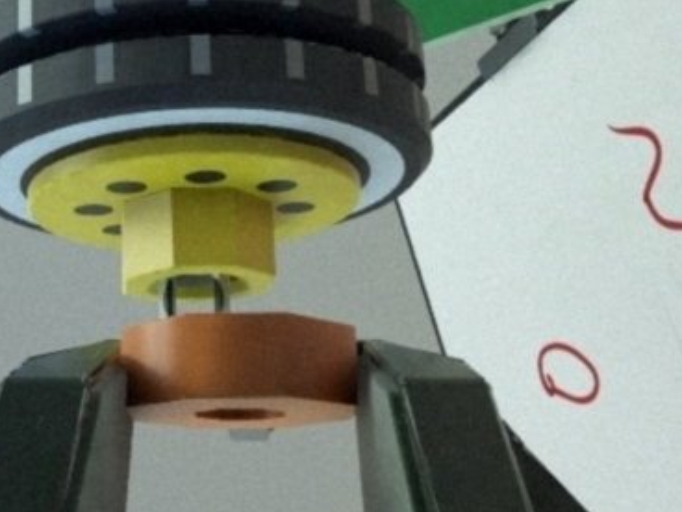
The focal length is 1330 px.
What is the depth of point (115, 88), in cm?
16.9
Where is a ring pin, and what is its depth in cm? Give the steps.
Location: (269, 349)
Edge pixels: (126, 376), (357, 376)
Span in the image = 357 - 126 = 231 px
True span: about 2.2 cm
Depth = focal length * true span / span in the image = 1330 * 2.2 / 231 = 12.7 cm
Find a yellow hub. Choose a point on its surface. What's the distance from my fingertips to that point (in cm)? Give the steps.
Where the fingertips would meet: pixel (245, 361), depth: about 14.1 cm
Yellow hub: pixel (197, 227), depth: about 18.8 cm
Forward = object depth - fingertip depth = 18.8 - 14.1 = 4.7 cm
Right of the fingertips: about -0.7 cm
Down from the fingertips: about -1.2 cm
Distance = sqrt(forward^2 + right^2 + down^2) = sqrt(4.7^2 + (-0.7)^2 + (-1.2)^2) = 4.9 cm
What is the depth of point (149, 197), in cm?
19.2
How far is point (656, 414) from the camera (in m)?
0.451
